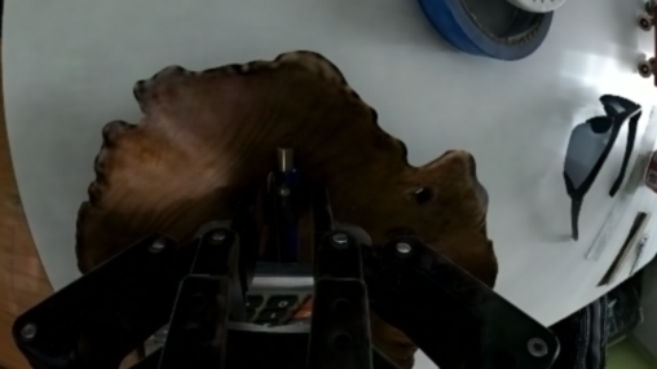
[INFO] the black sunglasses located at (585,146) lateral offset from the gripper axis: Right by 23.6 centimetres.
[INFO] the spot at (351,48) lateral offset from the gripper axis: Right by 3.2 centimetres.
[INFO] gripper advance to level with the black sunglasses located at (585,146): 4.3 centimetres.
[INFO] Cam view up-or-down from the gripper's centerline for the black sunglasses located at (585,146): Up.
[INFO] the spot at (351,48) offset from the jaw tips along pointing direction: 3.6 centimetres.
